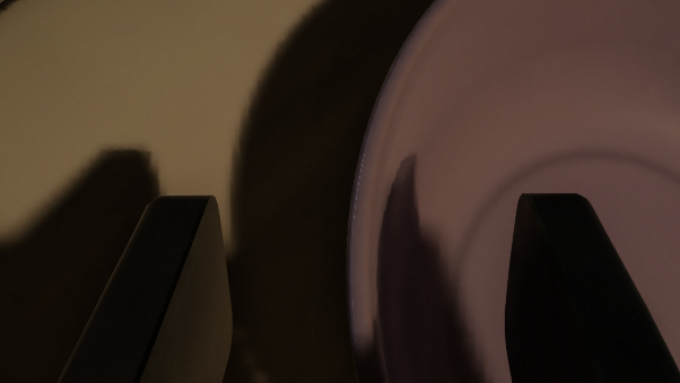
Query: The spot at pixel column 413, row 102 — depth?
Result: 8.8 cm
Query: The spot at pixel column 87, row 14 — depth?
Result: 12.1 cm
Query: The spot at pixel column 409, row 206 — depth?
Result: 11.0 cm
Query: The spot at pixel column 462, row 240 — depth?
Result: 11.7 cm
Query: The spot at pixel column 538, row 354 — depth?
Result: 6.7 cm
Query: The spot at pixel column 470, row 315 — depth?
Result: 11.3 cm
Query: Calculate the distance from the spot at pixel column 413, row 102 to the spot at pixel column 409, row 206.
Result: 2.6 cm
